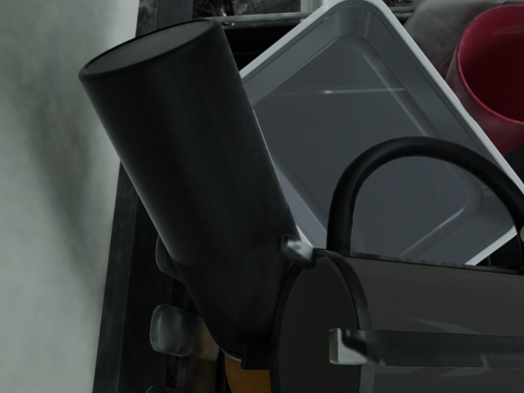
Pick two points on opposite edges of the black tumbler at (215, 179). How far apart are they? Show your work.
True size ≈ 15.4 cm
Endpoints: (141, 35), (277, 299)
Apparent size = √((277 - 141)² + (299 - 35)²) = 297 px
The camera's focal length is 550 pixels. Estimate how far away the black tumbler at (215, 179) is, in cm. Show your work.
Depth = focal length × true size / apparent size = 550 × 15.4 / 297 = 28.5 cm
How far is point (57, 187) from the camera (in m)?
0.324
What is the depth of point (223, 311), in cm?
29.9
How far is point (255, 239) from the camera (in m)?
0.281
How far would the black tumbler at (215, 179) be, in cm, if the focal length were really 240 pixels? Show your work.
Depth = focal length × true size / apparent size = 240 × 15.4 / 297 = 12.4 cm
